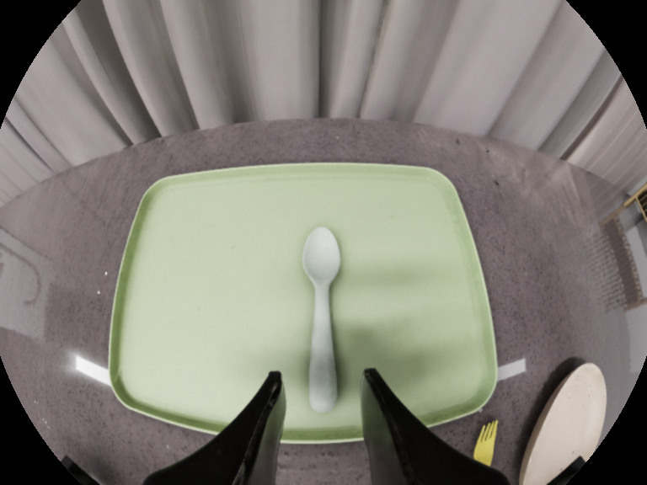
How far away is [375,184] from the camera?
0.25 metres

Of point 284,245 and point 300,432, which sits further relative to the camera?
point 284,245

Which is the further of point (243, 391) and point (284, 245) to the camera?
point (284, 245)

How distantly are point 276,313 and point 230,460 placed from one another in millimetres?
156

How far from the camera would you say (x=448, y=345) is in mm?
178

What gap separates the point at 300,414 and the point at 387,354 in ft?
0.29

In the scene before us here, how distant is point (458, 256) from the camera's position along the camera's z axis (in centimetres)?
21.5

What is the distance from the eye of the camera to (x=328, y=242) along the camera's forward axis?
0.21 m

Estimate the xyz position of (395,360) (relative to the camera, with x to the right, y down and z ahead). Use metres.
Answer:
(0.060, 0.099, 0.174)

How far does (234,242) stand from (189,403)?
15.9 centimetres

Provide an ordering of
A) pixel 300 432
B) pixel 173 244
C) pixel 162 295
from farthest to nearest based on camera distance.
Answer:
pixel 173 244 > pixel 162 295 > pixel 300 432

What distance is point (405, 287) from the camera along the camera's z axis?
0.20 m

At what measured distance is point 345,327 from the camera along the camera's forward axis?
0.19m

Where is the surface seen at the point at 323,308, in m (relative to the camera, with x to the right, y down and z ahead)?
(0.000, 0.053, 0.184)

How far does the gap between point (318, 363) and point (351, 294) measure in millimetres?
65

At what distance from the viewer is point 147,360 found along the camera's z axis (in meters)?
0.16

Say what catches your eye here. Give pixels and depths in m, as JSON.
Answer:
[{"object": "spoon", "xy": [325, 261], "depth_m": 0.207}, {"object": "yellow fork", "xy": [483, 451], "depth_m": 0.125}]

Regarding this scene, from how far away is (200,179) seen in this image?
246 mm
